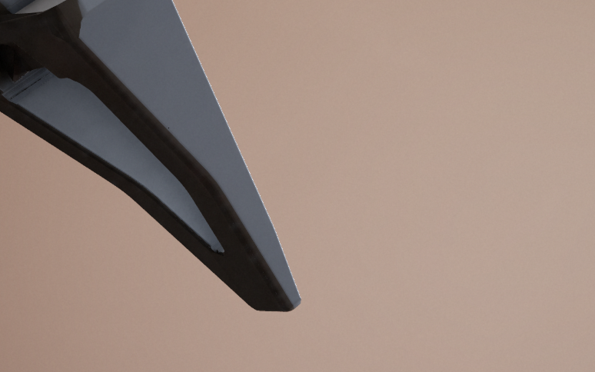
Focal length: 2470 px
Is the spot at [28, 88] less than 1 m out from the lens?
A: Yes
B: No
A

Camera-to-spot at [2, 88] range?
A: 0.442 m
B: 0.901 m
A

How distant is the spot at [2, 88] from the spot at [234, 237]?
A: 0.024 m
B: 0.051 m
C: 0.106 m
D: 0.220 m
B

